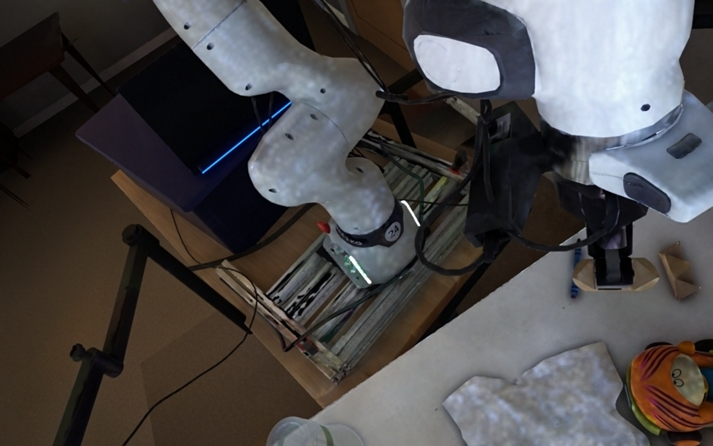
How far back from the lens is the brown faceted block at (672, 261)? Roughly 56.1cm from the viewpoint.
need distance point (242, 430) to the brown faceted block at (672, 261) Straight line: 169.0cm.
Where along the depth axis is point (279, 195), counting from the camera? The depth is 67.5cm.
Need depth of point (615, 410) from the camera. 49.2cm from the camera.
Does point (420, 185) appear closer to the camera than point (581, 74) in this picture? no
